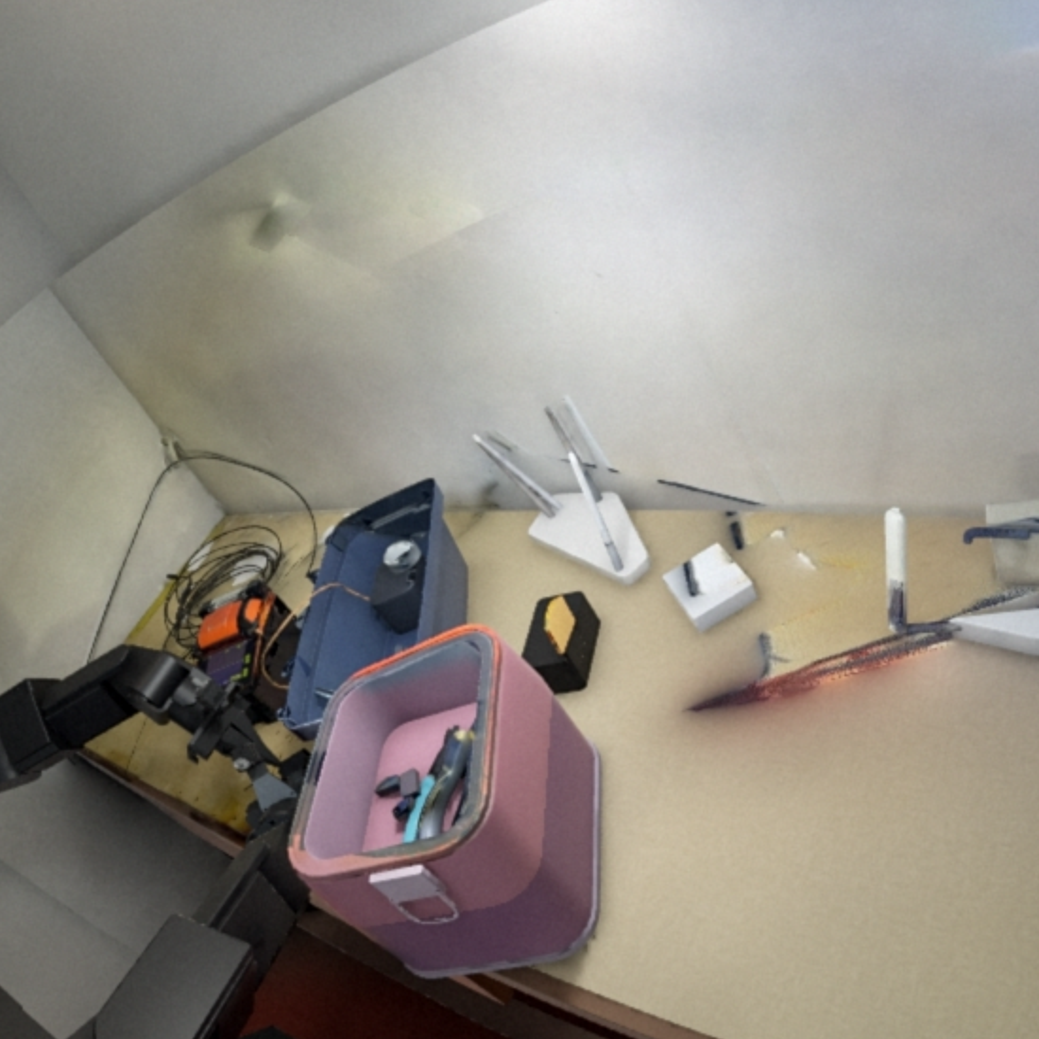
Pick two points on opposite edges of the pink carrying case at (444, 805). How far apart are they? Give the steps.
Actual size: about 32.1 cm
Endpoints: (444, 633), (444, 976)
Size in pixels = 976 - 633 = 343 px
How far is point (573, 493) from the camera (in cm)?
122.7
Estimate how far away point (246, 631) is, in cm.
121.0
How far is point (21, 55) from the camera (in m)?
1.10
